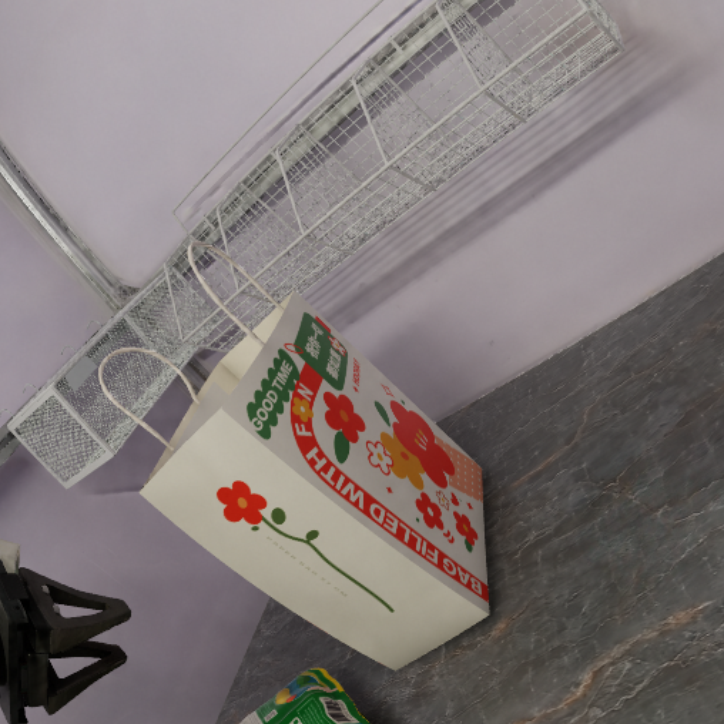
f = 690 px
the long white wire basket seen at (x=271, y=150) depth (from camera):
73.7 centimetres
the white paper bag seen at (x=264, y=488) depth (from camera):
50.8 centimetres
the spot at (x=576, y=569) depth (from camera):
50.3 centimetres
the spot at (x=577, y=528) depth (from camera):
53.7 centimetres
the mesh basket seen at (x=80, y=372) depth (from camera):
86.1 centimetres
the spot at (x=684, y=542) depth (from camera):
43.3 centimetres
d(the white paper bag seen at (x=264, y=488), the spot at (x=684, y=542)):
30.2 centimetres
the spot at (x=522, y=664) z-depth:
47.3 centimetres
